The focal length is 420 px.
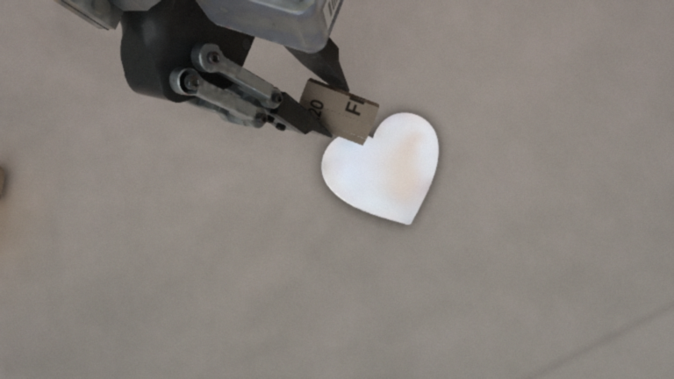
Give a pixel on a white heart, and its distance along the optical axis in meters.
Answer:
(402, 169), 0.312 meters

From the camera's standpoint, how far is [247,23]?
12.7 cm

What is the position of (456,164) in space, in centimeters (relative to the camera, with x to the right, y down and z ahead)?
(9.2, -1.9, 32.5)

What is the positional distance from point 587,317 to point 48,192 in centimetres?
40.7

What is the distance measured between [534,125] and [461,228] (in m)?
0.101

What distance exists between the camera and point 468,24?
336mm

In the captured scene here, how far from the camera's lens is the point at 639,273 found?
12.88 inches

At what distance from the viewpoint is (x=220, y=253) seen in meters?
0.305

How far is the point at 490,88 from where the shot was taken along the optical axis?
1.091 ft

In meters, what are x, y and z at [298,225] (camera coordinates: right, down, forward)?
(-0.028, 0.027, 0.311)

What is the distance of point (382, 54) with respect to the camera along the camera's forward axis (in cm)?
32.8

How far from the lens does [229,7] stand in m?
0.121

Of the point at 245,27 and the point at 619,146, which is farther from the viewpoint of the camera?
the point at 619,146

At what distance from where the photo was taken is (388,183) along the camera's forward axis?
31.0 cm

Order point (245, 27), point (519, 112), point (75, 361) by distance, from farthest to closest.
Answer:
point (519, 112)
point (75, 361)
point (245, 27)

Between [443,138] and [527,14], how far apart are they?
12.5 centimetres

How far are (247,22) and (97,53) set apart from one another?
0.244m

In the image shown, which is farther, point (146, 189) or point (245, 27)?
point (146, 189)
